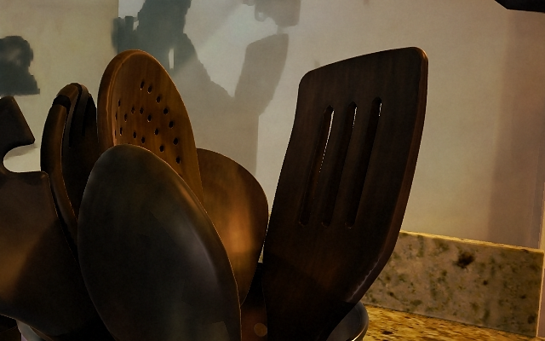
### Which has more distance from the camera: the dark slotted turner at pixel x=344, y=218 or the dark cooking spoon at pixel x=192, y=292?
The dark slotted turner, by depth.

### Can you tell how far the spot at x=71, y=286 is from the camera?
The spot at x=71, y=286 sits about 187 mm away.

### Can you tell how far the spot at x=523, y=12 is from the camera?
The depth is 702 mm.

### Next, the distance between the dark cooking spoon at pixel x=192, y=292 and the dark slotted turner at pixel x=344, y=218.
I get 105 mm.

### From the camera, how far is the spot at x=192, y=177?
Around 266 mm.

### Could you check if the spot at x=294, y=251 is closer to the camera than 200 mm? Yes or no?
no

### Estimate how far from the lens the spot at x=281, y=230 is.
Depth: 272 mm.

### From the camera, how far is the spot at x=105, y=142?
I'd estimate 195 mm.

